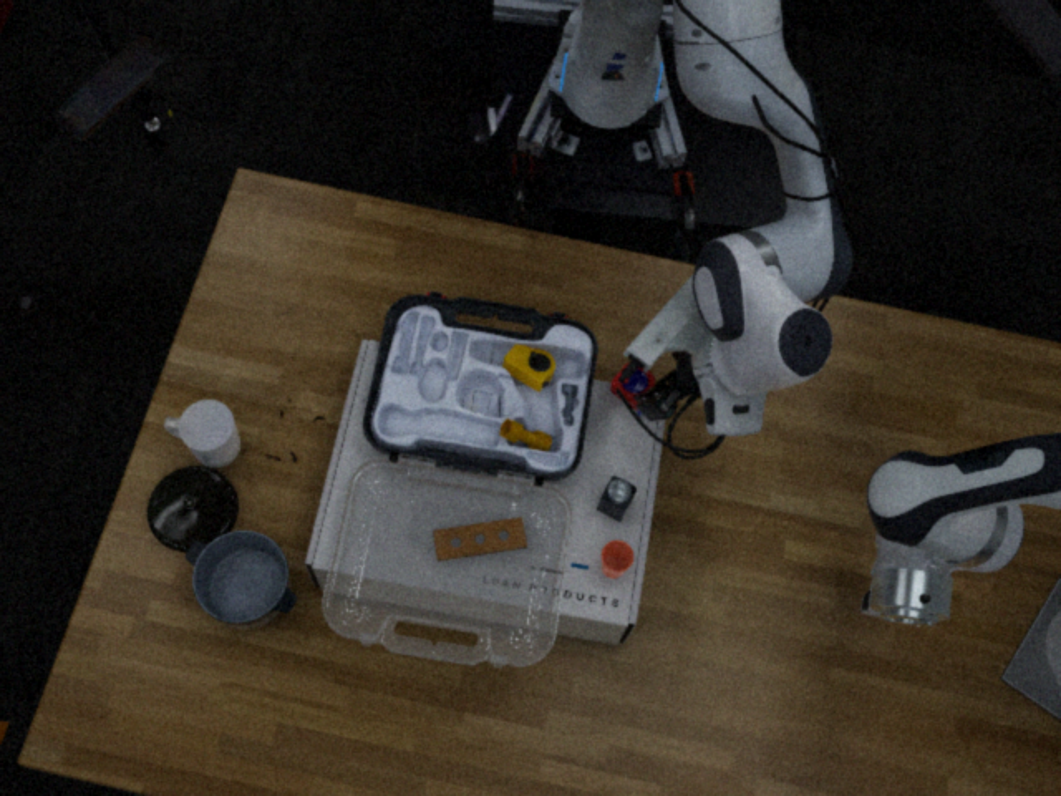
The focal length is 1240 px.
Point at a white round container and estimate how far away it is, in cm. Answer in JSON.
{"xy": [203, 422], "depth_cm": 165.7}
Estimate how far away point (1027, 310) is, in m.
2.722
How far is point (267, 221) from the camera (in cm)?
187.5
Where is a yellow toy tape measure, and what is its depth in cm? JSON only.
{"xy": [529, 362], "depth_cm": 163.3}
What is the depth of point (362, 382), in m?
1.654
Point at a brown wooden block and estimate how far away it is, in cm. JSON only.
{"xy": [448, 534], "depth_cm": 156.3}
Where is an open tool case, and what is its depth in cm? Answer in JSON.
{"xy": [453, 415], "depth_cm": 160.3}
